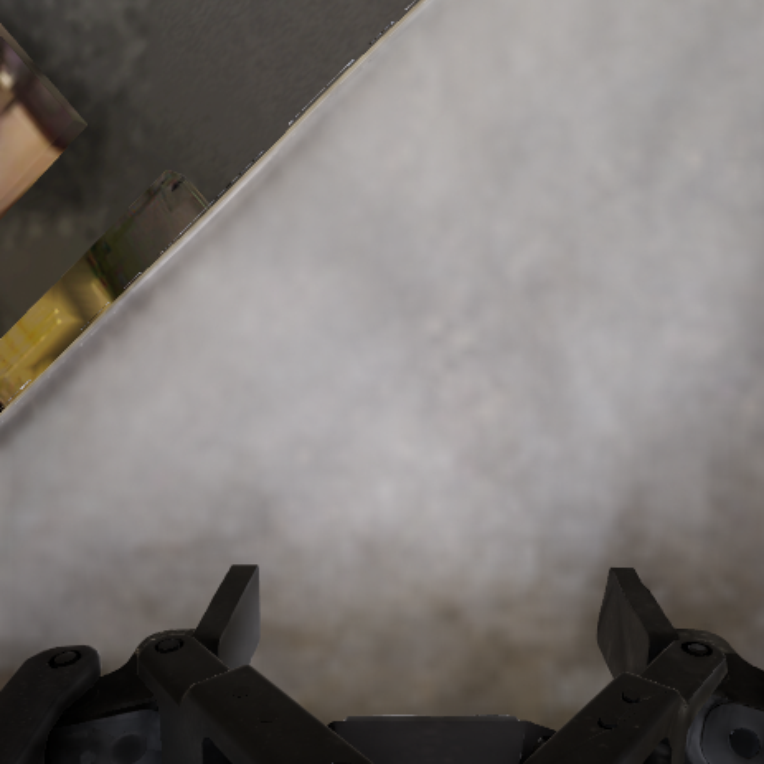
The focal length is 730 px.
Please tell me how far I should go up or down in the gripper's frame to center on the surface at (x=703, y=220).
a: 10.0 centimeters down
b: 10.0 centimeters up
Answer: b
Relative to the hand, does the surface at (x=703, y=220) fall on the left or right?
a: left
b: right
Answer: b
What left-right shift would put the TCP in line with the surface at (x=477, y=40)?
Answer: 1.7 centimeters to the right
pointing at the surface at (x=413, y=692): required horizontal and vertical move
a: 0.5 centimeters to the left; 5.3 centimeters down
b: 0.5 centimeters to the left; 5.3 centimeters up
Answer: a
